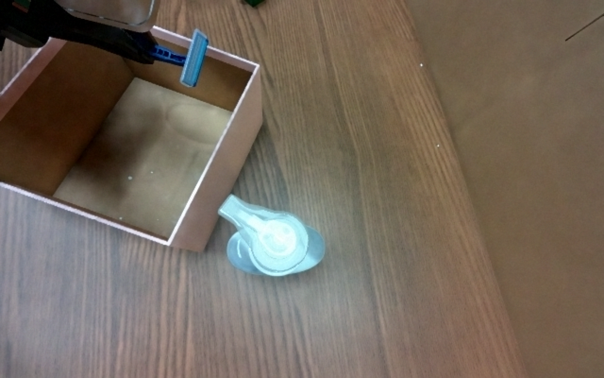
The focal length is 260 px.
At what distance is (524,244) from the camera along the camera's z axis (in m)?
0.289

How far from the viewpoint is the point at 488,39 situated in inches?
12.28

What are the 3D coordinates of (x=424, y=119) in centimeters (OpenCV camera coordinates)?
(18.1, -10.3, 38.5)

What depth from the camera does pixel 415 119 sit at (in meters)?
0.383

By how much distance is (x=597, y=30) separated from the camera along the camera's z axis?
0.216 m

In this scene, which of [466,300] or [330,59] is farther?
[330,59]

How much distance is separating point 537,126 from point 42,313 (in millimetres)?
537

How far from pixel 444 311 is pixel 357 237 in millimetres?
133

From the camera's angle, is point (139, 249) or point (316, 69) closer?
point (139, 249)

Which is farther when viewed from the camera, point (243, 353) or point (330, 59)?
point (330, 59)

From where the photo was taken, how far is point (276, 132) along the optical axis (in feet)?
1.148

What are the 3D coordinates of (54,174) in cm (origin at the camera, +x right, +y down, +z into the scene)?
(-27.1, -1.6, 28.4)

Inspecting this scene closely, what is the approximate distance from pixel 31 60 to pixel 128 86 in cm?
11.6

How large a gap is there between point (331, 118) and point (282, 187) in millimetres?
124

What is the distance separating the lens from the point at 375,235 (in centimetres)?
32.4

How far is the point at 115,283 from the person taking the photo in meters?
0.276

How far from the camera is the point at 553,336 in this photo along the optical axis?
0.268 metres
